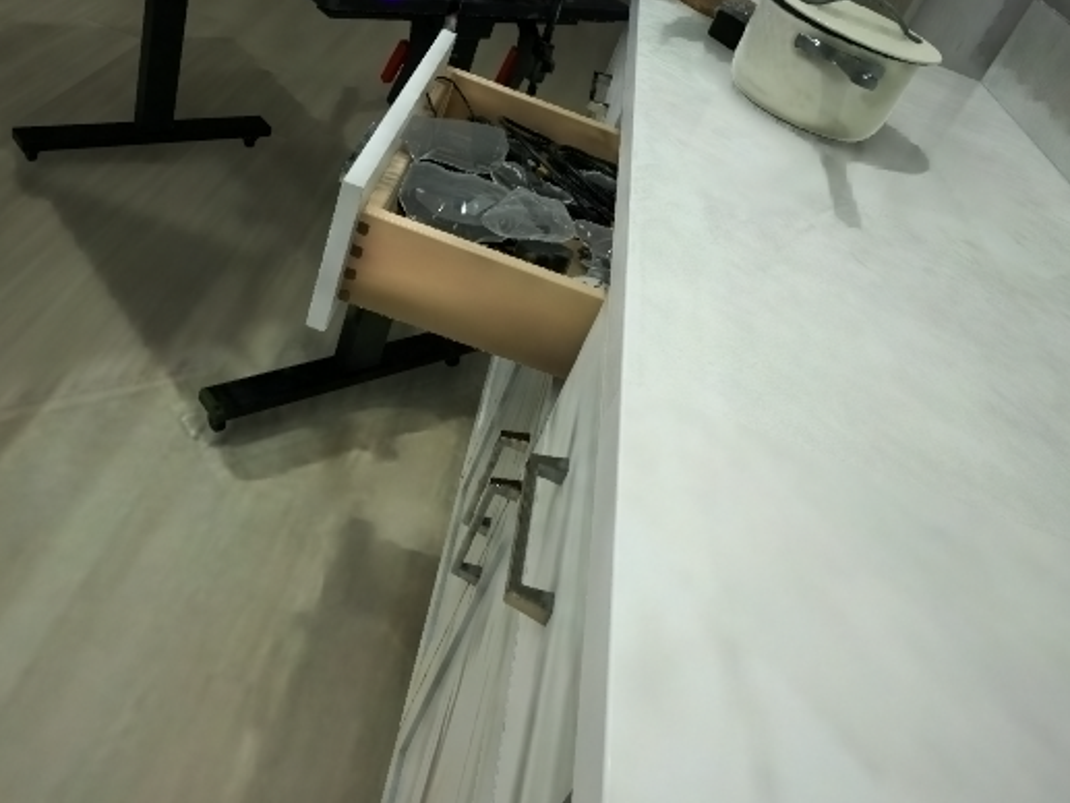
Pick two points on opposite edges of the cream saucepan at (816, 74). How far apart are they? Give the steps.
True span ≈ 19.1 cm
Opposite edges: (744, 33), (889, 115)
Span in pixels = √((889 − 744)² + (115 − 33)²) = 167 px
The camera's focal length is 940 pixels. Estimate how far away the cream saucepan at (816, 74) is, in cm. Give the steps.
Distance = focal length × true span ÷ span in pixels = 940 × 19.1 ÷ 167 = 107.5 cm
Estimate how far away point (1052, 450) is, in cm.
67.2
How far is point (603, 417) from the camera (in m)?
0.584
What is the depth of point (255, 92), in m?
2.832
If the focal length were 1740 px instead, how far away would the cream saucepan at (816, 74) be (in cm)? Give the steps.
Distance = focal length × true span ÷ span in pixels = 1740 × 19.1 ÷ 167 = 199.0 cm
